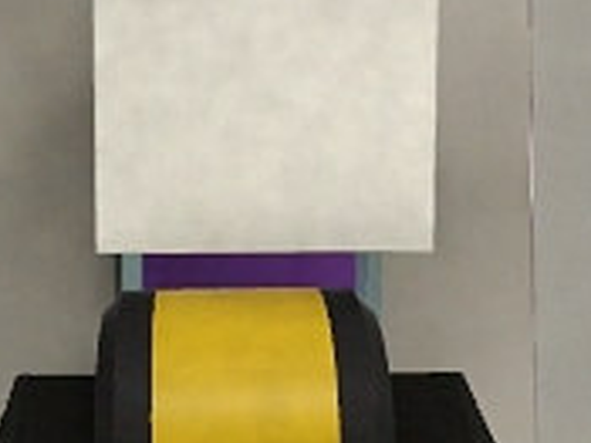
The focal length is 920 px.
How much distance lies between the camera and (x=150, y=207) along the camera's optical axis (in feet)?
0.395

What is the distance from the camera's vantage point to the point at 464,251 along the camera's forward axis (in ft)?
0.834

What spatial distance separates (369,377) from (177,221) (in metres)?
0.032

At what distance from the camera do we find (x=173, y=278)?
0.547 feet

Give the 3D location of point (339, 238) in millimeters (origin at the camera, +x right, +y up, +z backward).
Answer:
(6, -2, -123)

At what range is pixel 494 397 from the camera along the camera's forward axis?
0.256 meters

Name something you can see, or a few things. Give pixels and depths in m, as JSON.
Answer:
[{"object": "yellow cylinder", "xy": [187, 407], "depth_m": 0.107}]

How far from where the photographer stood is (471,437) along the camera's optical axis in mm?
115

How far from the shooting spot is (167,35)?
0.120 meters

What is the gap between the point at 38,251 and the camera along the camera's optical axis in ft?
0.797

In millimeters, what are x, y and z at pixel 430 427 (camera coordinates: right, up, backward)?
(17, -26, -116)

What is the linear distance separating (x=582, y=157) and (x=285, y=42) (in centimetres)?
101.5

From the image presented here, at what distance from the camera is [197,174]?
121mm
